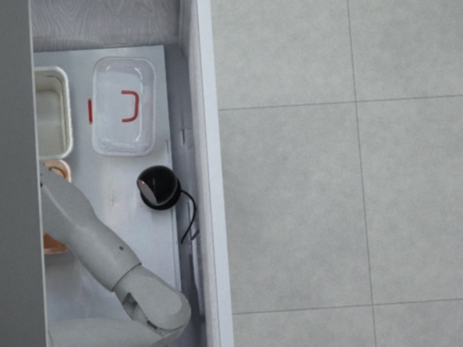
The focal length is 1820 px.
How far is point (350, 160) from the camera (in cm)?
532.2
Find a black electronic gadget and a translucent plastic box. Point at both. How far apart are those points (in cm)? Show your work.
Black electronic gadget: at (160, 184), depth ≈ 438.2 cm
Translucent plastic box: at (129, 87), depth ≈ 441.8 cm
Offset across the image ≈ 24.7 cm
Depth offset = 441.8 - 438.2 = 3.6 cm
Straight-line distance = √(offset across the image² + depth offset²) = √(24.7² + 3.6²) = 25.0 cm
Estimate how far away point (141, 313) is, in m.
4.010
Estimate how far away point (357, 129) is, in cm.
533.8
